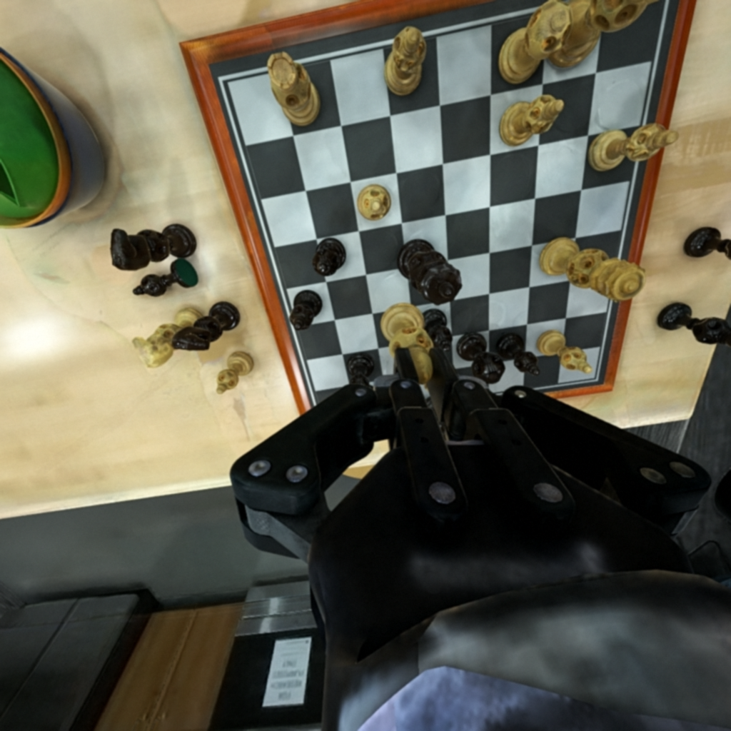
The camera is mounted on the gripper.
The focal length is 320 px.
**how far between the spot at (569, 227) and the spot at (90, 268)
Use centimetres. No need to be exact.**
Approximately 47 cm

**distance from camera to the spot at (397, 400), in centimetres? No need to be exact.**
Approximately 12 cm

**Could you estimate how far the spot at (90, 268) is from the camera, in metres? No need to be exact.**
Approximately 0.33 m

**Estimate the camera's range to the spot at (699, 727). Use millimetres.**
Approximately 26 mm

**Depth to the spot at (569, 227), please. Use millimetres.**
Approximately 296 mm

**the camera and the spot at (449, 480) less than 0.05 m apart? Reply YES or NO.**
NO

